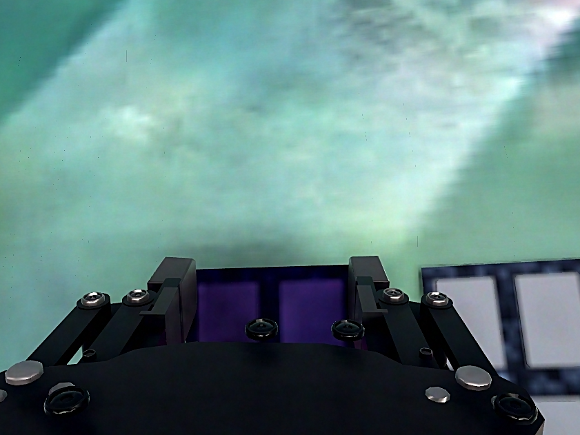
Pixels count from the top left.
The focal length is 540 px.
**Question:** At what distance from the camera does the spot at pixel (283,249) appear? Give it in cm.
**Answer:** 18.5 centimetres

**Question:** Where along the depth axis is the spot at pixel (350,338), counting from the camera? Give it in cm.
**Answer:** 9.6 centimetres

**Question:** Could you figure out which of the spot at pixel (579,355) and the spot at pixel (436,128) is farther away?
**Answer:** the spot at pixel (436,128)

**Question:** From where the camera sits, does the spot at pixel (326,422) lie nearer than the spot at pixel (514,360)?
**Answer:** yes

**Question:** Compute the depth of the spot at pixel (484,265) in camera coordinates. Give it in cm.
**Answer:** 16.8 centimetres

